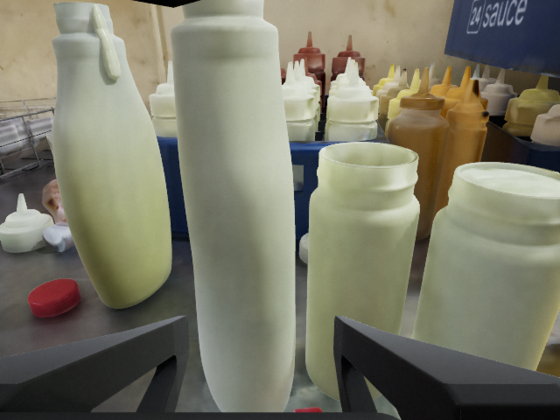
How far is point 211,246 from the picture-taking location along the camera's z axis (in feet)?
0.503

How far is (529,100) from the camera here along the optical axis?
402 mm

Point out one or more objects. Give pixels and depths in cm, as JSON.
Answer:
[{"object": "paper-lined wire tray", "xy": [18, 141], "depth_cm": 61.1}, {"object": "red bottle cap", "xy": [63, 296], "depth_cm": 29.9}, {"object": "pale bottle", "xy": [379, 196], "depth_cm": 16.6}]

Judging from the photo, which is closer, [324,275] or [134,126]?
[324,275]

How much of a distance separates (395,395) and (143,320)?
268mm

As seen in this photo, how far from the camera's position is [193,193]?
0.505ft

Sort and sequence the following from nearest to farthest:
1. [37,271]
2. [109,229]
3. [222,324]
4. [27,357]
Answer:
[27,357], [222,324], [109,229], [37,271]

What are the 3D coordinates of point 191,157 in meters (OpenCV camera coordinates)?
(-0.037, -0.022, 0.149)

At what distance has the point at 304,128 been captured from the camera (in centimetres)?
38.5

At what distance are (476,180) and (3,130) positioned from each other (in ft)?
2.345

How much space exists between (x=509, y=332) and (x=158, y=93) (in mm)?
388

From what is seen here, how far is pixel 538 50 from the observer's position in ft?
1.131

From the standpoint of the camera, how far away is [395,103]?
0.418 m

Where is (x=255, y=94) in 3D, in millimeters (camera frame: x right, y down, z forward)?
(-10, -46, 142)

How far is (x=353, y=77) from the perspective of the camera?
1.230 feet

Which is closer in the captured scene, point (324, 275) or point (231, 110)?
point (231, 110)

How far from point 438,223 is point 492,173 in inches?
1.36

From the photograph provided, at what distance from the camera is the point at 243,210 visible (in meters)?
0.140
